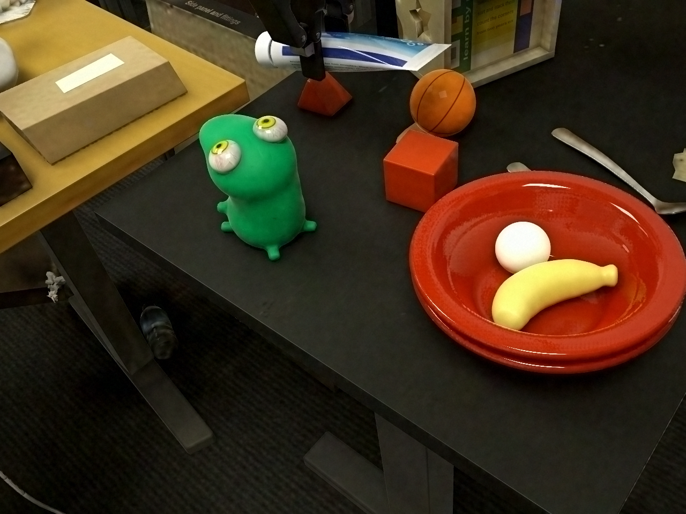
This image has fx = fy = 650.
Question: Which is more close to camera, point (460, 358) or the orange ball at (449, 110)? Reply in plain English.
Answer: That's point (460, 358).

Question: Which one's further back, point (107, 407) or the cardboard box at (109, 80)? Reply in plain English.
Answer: Point (107, 407) sits farther back.

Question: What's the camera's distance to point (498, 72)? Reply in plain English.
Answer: Roughly 68.3 cm from the viewpoint.

